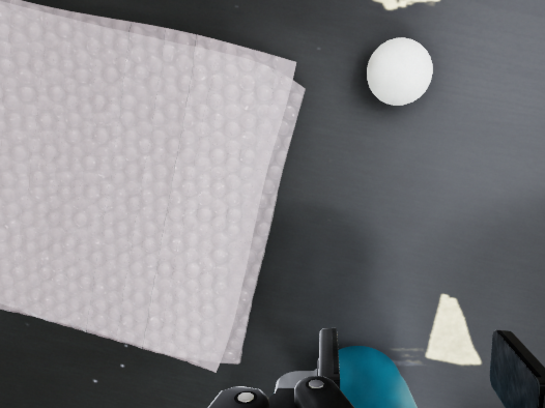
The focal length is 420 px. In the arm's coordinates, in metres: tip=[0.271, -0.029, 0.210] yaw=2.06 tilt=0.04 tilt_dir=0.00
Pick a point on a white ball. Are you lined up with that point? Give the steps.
White ball: pixel (385, 69)
Where the gripper would land: (379, 252)
Gap right in the picture ≈ -0.002 m
Gap up in the picture ≈ 0.118 m
Picture right, in the arm's axes = (cos(yaw), sin(yaw)) = (cos(2.06), sin(2.06)) = (-0.470, 0.883)
Picture up, in the arm's axes = (-sin(yaw), cos(yaw)) = (-0.883, -0.470)
Move = gap right * picture right + gap up * picture up = -0.002 * (-0.470, 0.883) + 0.118 * (-0.883, -0.470) = (-0.103, -0.057) m
New position = tip + move = (0.271, -0.029) + (-0.103, -0.057) = (0.168, -0.086) m
Distance to move = sqrt((-0.103)^2 + (-0.057)^2) = 0.118 m
Lined up (within 0.02 m)? 0.118 >= 0.02, so no
